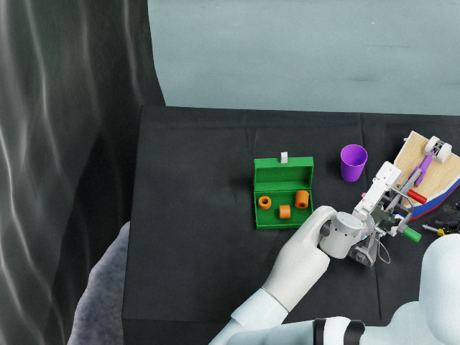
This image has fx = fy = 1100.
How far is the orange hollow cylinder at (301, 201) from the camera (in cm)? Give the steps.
Real size ≈ 4.2 cm
Edges: (301, 208), (302, 190)
Size in pixels = √((302 − 301)² + (208 − 190)²) = 18 px
Depth = focal length × real size / size in pixels = 1100 × 4.2 / 18 = 256.7 cm
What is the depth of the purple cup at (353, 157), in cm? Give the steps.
Real size ≈ 9.2 cm
Edges: (353, 144), (353, 181)
Size in pixels = 181 − 144 = 37 px
Depth = focal length × real size / size in pixels = 1100 × 9.2 / 37 = 273.5 cm
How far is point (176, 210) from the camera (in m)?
2.602
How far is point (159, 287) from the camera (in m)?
2.488
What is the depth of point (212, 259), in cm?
253.0
